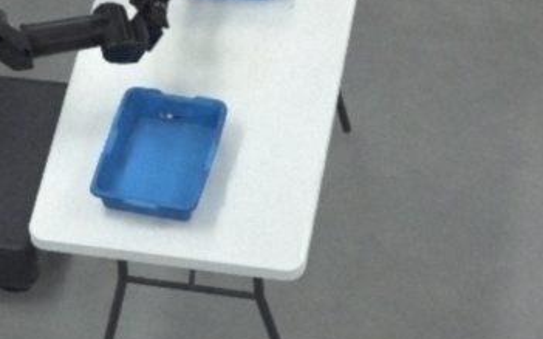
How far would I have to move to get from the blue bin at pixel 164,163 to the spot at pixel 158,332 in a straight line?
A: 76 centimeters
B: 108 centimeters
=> A
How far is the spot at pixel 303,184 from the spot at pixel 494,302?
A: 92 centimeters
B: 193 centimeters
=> A
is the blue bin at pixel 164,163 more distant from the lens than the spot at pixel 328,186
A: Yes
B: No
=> B
